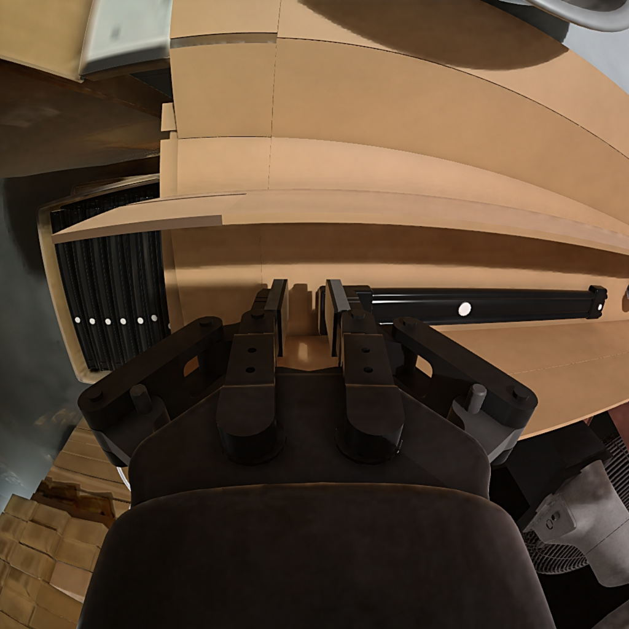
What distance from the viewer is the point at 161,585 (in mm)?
19

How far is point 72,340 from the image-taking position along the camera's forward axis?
1.425 ft

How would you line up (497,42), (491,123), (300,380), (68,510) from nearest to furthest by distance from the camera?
(300,380) < (497,42) < (491,123) < (68,510)

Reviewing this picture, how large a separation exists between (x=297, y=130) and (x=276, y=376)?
14.3 centimetres

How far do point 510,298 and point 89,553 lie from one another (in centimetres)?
79.9

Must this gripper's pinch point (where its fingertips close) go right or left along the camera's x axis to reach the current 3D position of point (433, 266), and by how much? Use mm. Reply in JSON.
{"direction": "right", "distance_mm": 84}

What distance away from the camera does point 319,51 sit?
0.398 feet

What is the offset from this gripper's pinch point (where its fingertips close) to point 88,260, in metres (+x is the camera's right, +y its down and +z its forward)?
(-0.348, -0.078, 0.247)

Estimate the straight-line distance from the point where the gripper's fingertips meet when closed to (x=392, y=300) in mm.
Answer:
74

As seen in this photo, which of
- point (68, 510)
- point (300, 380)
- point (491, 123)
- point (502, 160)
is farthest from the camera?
point (68, 510)

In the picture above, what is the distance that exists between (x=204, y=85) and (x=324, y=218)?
0.422ft

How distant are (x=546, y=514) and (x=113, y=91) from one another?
882 millimetres

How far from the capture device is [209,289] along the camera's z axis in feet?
0.646

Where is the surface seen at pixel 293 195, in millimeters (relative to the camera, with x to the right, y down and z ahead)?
(-8, -44, 111)

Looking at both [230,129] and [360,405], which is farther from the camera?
[230,129]

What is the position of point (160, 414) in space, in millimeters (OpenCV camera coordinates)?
(-43, 28, 77)

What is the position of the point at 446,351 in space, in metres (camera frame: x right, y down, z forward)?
(0.042, 0.012, 0.095)

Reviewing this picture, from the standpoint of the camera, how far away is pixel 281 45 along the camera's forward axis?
0.386 ft

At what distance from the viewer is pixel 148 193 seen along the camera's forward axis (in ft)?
1.260

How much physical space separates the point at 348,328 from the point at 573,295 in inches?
9.53

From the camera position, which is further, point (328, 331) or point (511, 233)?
point (328, 331)

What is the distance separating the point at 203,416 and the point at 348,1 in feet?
0.619

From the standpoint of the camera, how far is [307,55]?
12.3 cm

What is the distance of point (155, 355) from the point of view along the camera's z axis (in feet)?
0.293

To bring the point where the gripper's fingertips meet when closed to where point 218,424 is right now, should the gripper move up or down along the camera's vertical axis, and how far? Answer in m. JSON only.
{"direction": "down", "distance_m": 0.027}

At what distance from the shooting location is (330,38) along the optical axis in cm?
11.6

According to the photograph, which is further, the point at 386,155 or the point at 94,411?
the point at 386,155
